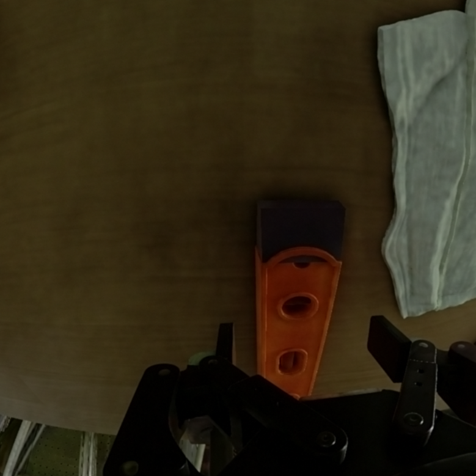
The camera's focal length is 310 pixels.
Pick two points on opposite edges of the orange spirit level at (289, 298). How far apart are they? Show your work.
Actual size ≈ 4.5 cm
Endpoints: (256, 297), (333, 300)
Size in pixels = √((333 - 256)² + (300 - 297)²) = 77 px
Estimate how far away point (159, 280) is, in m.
0.18
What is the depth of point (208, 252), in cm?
17.0
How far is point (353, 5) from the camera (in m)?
0.09
